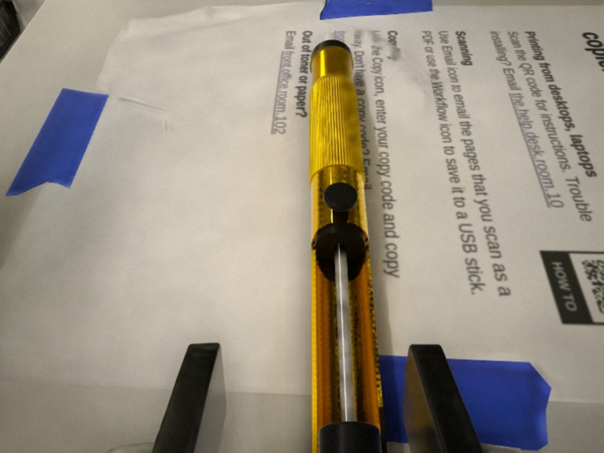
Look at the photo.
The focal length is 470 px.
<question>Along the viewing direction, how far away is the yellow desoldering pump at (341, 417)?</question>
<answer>12.0 cm</answer>
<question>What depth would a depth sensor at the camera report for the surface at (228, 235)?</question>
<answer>17.0 cm</answer>
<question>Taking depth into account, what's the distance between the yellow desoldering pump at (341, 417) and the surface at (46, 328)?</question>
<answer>9.7 cm</answer>
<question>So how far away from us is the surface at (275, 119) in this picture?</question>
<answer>20.7 cm</answer>
